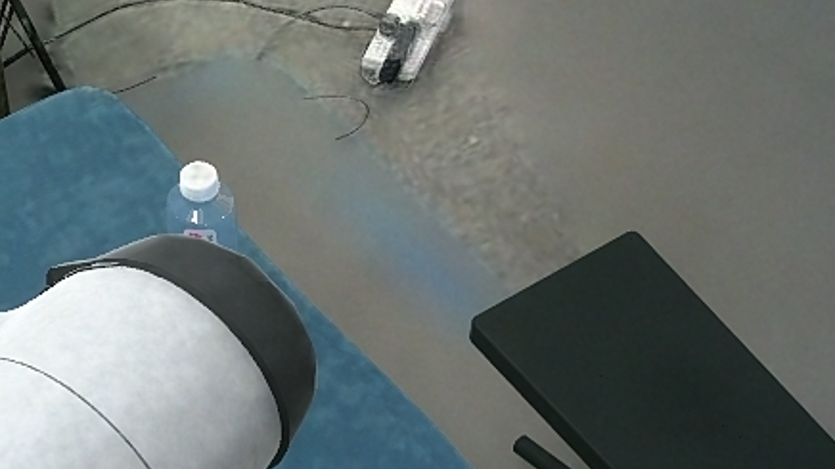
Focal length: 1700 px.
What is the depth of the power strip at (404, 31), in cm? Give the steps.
Actual span: about 9.1 cm
Edges: (381, 20), (430, 45)
Span in pixels = sqrt((430 - 381)^2 + (45 - 20)^2) = 55 px
Depth = focal length * actual span / span in pixels = 1700 * 9.1 / 55 = 281.3 cm
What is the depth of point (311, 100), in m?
2.75
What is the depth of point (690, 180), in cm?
264.0
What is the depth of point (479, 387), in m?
2.38
